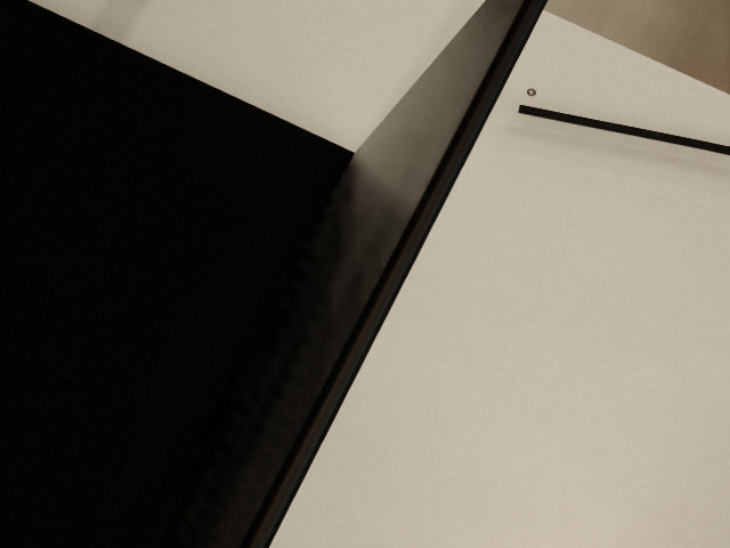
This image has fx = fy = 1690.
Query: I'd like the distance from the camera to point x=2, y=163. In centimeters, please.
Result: 82.4
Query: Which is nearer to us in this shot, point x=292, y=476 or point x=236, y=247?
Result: point x=292, y=476
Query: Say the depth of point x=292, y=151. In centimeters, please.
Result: 85.2
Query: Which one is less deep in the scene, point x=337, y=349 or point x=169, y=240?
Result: point x=337, y=349
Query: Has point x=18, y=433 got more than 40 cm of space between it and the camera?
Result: Yep.
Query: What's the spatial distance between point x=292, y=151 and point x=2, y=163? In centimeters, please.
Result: 14.3
